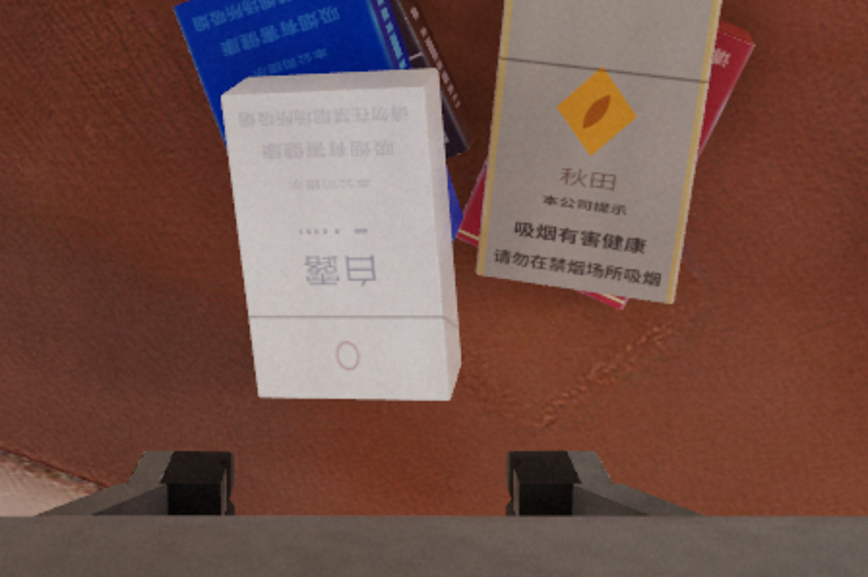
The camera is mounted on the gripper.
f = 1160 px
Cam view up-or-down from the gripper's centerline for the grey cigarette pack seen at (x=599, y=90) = up
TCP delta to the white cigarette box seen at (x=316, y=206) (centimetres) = 1.4 to the left, then 3.1 up, then 11.6 forward
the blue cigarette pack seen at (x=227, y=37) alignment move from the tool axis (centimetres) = 4.0 to the left, then 7.6 up
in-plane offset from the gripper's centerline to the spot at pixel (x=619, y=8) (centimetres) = 6.5 to the right, then 8.4 up
